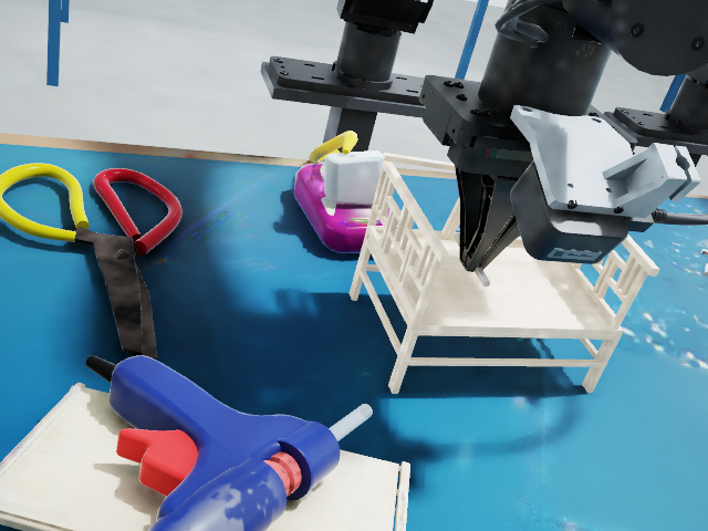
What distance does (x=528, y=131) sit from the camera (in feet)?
1.166

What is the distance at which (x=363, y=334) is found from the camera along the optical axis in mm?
485

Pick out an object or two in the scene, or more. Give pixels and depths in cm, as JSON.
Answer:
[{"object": "yellow bent strip", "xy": [341, 142], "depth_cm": 58.9}, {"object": "blue glue gun", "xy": [231, 477], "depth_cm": 27.6}, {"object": "red yellow handled scissors", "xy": [128, 279], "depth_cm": 46.0}]

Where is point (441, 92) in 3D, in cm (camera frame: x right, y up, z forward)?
(4.5, 8.9, 39.7)

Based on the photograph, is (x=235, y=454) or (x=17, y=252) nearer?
(x=235, y=454)

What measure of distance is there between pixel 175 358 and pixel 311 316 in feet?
0.319

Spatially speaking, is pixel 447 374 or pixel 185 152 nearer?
pixel 447 374

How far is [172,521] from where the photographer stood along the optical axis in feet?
0.824

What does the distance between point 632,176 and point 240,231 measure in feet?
0.969

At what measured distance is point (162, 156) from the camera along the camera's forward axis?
2.061 ft

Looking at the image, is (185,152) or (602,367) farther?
(185,152)

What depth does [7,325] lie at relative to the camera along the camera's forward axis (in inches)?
16.41

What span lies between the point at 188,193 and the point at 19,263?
154mm

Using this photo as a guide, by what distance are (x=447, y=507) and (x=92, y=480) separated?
0.565 ft

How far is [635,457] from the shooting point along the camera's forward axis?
0.445 metres

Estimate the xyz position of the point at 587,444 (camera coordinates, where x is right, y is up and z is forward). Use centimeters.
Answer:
(13.5, -10.3, 44.6)

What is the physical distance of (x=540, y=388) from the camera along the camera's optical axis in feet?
1.575

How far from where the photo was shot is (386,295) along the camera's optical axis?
0.529m
